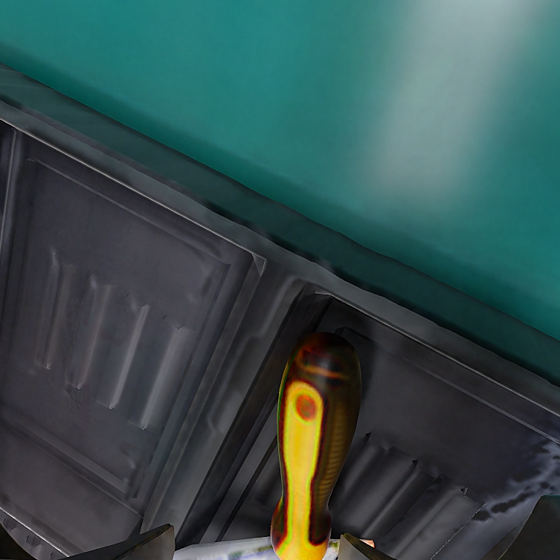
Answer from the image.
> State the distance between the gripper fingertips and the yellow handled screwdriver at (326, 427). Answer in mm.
46 millimeters.
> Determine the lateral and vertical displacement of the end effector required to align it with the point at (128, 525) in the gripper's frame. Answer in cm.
Move 8.2 centimeters left and 9.5 centimeters down.
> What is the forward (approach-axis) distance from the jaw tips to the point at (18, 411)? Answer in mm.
Around 122 millimeters forward.
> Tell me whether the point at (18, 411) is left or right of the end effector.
The answer is left.
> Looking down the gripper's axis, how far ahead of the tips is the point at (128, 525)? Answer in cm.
Close to 8.4 centimeters.
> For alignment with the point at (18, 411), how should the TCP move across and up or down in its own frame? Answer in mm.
You'd move 163 millimeters left and 43 millimeters down.
